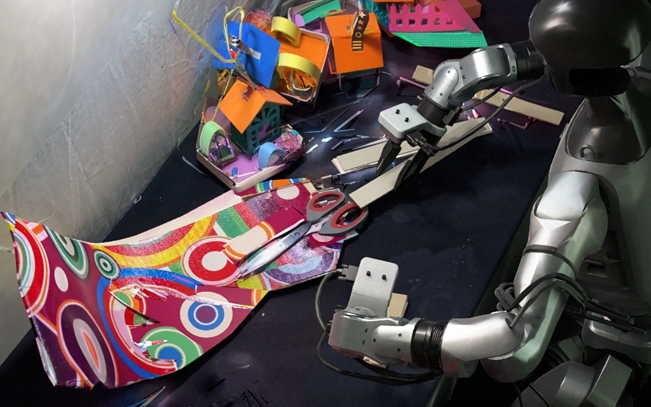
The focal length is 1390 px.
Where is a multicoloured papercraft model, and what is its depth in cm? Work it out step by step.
Position in the image: (261, 140)
Edge pixels: (206, 167), (275, 91)
Size in pixels = sqrt((275 - 206)^2 + (167 - 91)^2) = 103 px
Actual size ≈ 15.8 cm
Distance = focal length * actual size / size in pixels = 1390 * 15.8 / 103 = 213.2 cm
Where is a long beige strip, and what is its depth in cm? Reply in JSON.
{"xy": [363, 158], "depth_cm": 213.6}
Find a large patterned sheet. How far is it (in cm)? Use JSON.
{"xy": [114, 314], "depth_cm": 186.3}
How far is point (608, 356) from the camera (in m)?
1.94
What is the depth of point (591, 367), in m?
1.98
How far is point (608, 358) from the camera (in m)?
1.94
